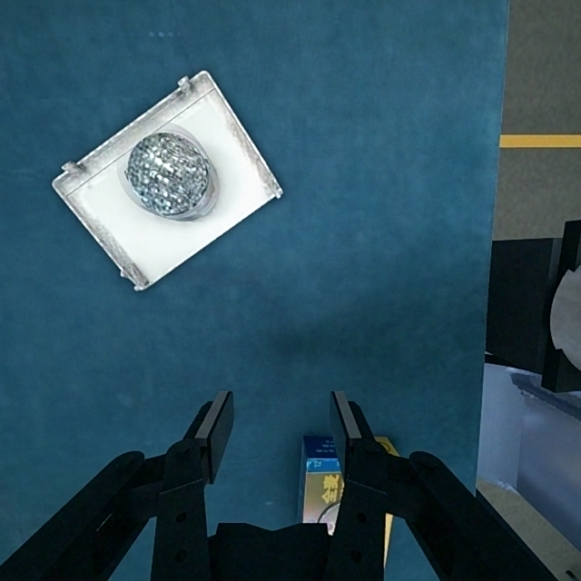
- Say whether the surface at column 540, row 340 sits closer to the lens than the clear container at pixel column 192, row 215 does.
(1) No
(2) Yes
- 1
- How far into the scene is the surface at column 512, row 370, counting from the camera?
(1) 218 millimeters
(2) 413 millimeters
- 2
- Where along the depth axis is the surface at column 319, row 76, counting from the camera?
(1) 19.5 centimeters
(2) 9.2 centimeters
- 1
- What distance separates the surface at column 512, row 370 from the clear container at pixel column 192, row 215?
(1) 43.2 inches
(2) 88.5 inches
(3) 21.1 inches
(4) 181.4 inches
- 3
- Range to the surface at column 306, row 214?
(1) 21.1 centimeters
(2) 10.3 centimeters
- 1
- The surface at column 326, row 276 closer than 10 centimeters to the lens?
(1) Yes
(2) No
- 2
